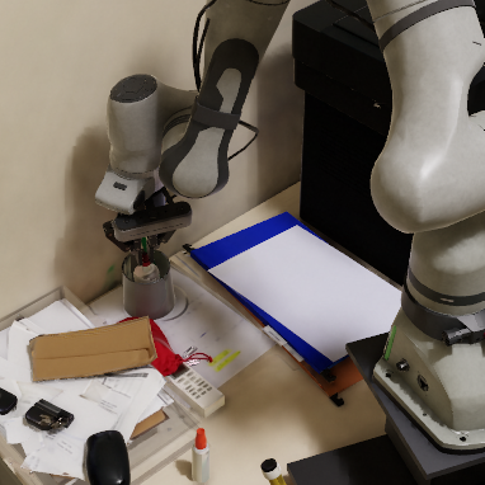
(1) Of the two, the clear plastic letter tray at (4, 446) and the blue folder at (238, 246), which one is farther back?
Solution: the blue folder
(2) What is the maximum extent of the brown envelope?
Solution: roughly 0.20 m
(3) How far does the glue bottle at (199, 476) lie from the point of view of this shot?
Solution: roughly 1.50 m
